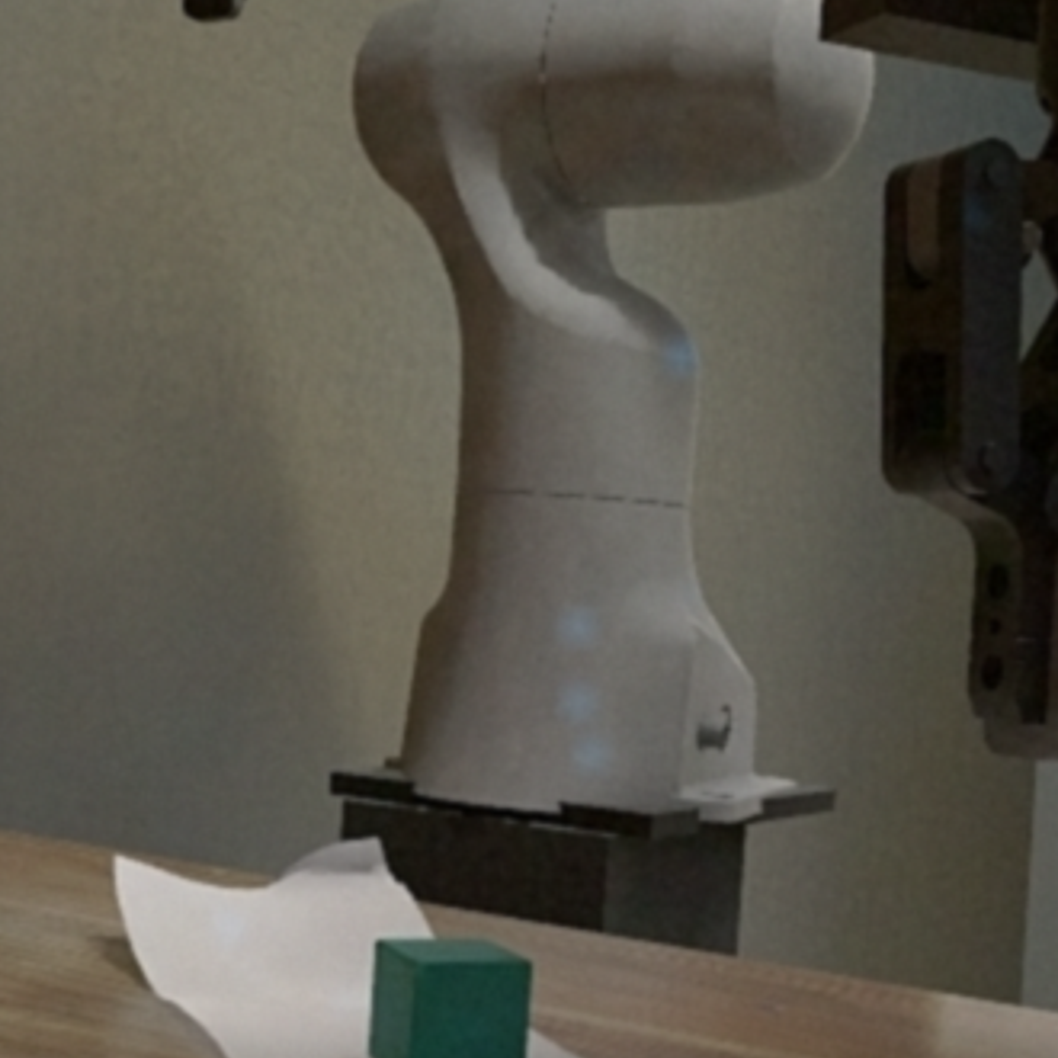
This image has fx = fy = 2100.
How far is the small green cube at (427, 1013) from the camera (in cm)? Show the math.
True span: about 3.4 cm
Edges: (371, 1013), (529, 1013)
Span in the image = 529 - 371 = 158 px
Distance from the camera = focal length * true span / span in the image = 2100 * 3.4 / 158 = 45.2 cm
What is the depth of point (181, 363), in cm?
150.9
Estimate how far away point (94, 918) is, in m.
0.61
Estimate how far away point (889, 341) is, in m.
0.37
